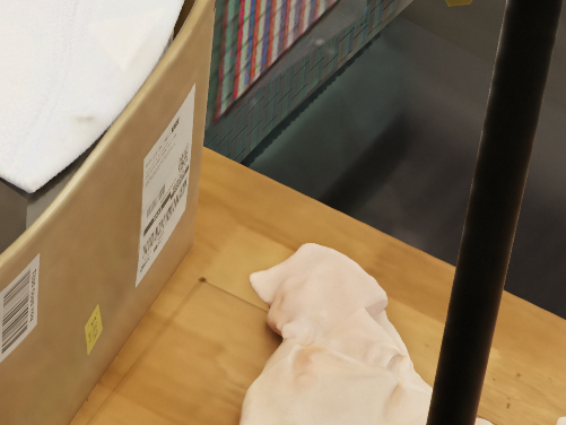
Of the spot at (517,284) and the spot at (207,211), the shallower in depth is the spot at (207,211).
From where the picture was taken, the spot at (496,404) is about 231 cm away.
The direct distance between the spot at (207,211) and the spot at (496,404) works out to 32 cm.
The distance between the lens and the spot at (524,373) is 233 cm.
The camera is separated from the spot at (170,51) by 212 cm.
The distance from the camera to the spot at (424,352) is 234 cm.
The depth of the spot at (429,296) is 239 cm.
